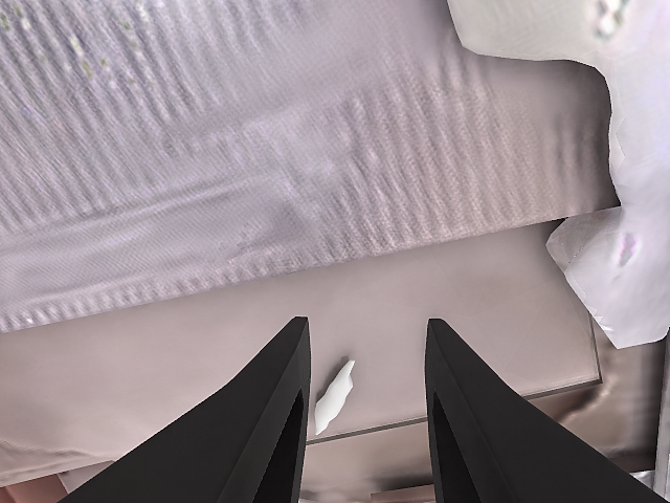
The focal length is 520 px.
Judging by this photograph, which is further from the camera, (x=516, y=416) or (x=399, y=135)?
(x=399, y=135)

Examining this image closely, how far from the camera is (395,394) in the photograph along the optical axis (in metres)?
0.198

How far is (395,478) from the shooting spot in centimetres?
22.8

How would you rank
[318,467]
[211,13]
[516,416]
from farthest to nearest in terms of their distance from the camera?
[318,467]
[211,13]
[516,416]

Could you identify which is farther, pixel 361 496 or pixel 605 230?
pixel 361 496

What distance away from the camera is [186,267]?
0.497 feet

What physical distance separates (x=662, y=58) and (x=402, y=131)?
0.055 metres

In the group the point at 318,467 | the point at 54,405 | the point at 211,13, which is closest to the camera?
the point at 211,13

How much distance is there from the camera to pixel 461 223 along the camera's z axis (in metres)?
0.139

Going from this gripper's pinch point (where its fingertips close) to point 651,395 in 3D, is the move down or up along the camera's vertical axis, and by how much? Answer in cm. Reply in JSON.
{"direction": "down", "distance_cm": 3.3}

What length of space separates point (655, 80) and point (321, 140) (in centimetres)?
7.1

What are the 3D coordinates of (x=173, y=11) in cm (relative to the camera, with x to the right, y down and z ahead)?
(-3.7, -5.5, 11.9)

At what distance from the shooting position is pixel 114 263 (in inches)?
6.01

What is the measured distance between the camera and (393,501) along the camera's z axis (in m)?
0.217

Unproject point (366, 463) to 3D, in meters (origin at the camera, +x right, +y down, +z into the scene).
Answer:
(0.014, 0.090, 0.223)

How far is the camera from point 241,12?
0.388 ft

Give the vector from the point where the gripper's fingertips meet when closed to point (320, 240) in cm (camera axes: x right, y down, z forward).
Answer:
(-1.1, -2.2, 3.3)

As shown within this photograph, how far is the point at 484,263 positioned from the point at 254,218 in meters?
0.071

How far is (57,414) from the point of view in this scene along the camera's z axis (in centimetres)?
20.8

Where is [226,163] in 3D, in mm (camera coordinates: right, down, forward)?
(-28, -23, 136)

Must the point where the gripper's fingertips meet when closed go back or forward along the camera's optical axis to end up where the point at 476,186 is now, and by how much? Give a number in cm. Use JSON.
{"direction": "forward", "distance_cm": 2.2}

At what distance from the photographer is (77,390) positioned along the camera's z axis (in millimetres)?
200

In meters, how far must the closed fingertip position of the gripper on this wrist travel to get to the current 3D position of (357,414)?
0.105

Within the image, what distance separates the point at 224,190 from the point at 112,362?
0.091 meters

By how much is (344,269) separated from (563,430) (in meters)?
0.103

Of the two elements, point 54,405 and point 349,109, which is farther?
point 54,405

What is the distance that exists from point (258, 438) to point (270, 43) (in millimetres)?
90
